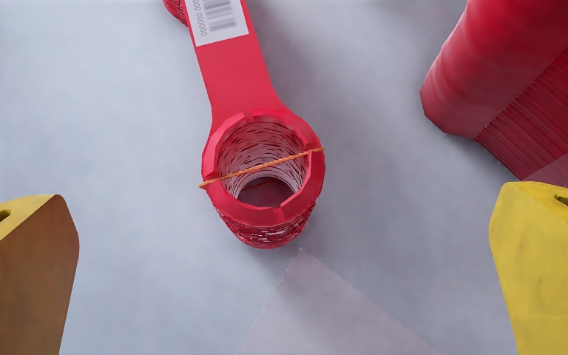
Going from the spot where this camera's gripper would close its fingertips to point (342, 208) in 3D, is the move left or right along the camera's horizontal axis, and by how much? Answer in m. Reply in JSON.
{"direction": "right", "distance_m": 0.027}

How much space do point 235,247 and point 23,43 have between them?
0.142m

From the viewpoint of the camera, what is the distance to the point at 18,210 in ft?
0.279

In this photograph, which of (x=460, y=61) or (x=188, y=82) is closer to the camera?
(x=460, y=61)

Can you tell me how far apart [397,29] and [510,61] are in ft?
0.297

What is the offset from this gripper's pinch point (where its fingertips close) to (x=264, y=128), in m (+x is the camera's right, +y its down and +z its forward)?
(-0.006, -0.022, 0.075)

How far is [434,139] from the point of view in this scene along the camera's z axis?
25.0cm

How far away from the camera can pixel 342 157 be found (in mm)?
248

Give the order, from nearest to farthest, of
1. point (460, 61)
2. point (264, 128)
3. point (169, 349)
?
1. point (264, 128)
2. point (460, 61)
3. point (169, 349)

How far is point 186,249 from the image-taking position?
240 millimetres

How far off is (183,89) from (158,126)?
2.1 centimetres

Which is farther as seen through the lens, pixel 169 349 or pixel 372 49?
pixel 372 49

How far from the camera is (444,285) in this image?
23.7cm

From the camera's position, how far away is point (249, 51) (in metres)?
0.170

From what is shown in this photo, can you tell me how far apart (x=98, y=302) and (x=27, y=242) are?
16.4 centimetres

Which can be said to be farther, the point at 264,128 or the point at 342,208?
the point at 342,208

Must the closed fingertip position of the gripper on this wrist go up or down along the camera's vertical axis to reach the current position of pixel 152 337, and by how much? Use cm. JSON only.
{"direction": "down", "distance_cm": 6.3}

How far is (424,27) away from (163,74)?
0.127 m

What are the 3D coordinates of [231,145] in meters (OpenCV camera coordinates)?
(-0.017, -0.010, 0.175)

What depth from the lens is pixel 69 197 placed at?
244 millimetres

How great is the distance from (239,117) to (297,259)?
0.315 ft

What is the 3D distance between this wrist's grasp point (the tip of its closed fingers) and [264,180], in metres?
0.148

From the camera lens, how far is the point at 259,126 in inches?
6.76

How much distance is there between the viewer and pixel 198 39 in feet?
0.561

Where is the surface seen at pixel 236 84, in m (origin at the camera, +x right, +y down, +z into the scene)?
(-0.015, -0.029, 0.168)

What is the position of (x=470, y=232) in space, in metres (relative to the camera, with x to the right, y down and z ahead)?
(0.084, 0.025, 0.242)

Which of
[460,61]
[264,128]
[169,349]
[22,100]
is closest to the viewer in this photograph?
[264,128]
